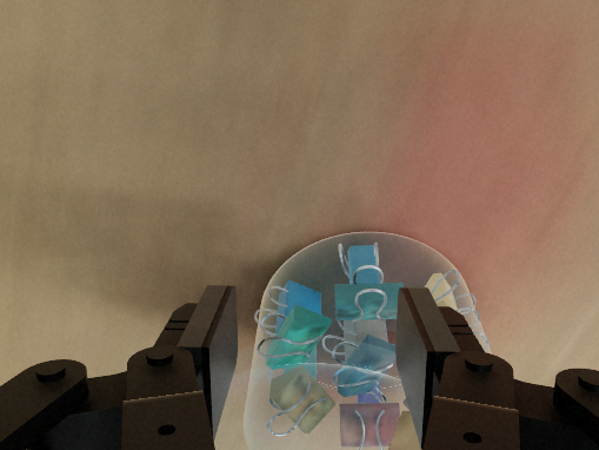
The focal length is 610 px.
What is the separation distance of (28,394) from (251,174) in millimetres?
144

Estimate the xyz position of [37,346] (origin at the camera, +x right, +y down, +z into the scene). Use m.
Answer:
(-0.124, 0.057, 0.286)

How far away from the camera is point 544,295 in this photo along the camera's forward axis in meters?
0.261

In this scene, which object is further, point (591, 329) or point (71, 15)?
point (591, 329)

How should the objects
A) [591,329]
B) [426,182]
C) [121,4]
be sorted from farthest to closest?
1. [591,329]
2. [426,182]
3. [121,4]

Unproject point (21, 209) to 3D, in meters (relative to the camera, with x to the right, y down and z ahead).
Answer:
(-0.113, -0.006, 0.246)

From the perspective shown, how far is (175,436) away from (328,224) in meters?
0.168

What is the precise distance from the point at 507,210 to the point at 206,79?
0.412ft

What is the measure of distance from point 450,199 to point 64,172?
15.1 centimetres

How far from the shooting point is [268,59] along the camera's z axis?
0.695ft

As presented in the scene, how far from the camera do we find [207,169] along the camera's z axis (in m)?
0.235

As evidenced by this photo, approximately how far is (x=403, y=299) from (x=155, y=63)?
12.5 centimetres

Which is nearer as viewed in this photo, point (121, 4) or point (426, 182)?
point (121, 4)

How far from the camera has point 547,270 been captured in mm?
255

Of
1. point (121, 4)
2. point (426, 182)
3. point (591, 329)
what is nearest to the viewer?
point (121, 4)

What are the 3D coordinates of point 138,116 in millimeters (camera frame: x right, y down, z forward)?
(-59, -40, 224)

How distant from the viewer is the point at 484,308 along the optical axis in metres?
0.266

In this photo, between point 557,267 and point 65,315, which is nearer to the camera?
point 557,267

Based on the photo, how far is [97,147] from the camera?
23.1 cm

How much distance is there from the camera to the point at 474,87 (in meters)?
0.215

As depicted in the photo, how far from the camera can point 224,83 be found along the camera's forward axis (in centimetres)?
21.7

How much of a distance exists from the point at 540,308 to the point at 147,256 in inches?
6.67

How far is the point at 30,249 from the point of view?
0.257 metres
